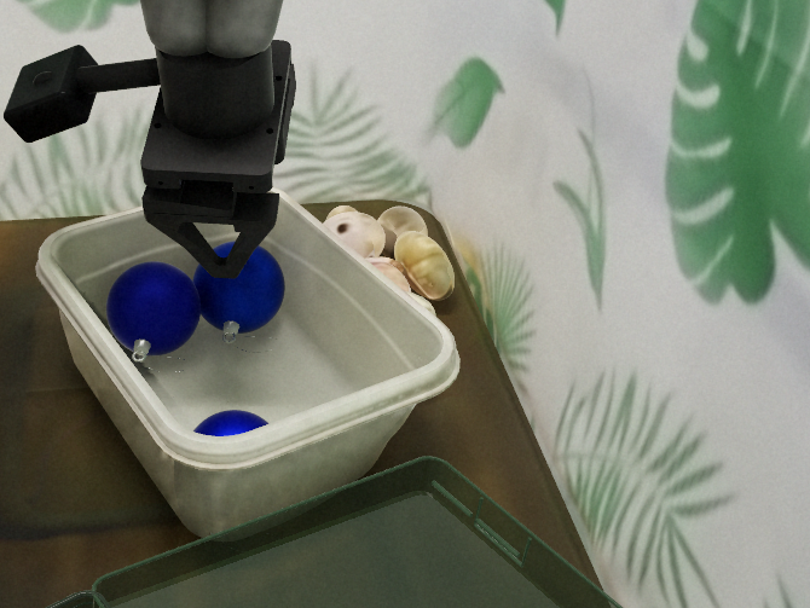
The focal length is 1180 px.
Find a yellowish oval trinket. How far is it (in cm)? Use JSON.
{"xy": [423, 253], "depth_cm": 74.1}
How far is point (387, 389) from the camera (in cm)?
55.9
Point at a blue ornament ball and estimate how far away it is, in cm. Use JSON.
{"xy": [143, 319], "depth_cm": 66.6}
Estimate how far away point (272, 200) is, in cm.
59.7
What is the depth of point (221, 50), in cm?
55.5
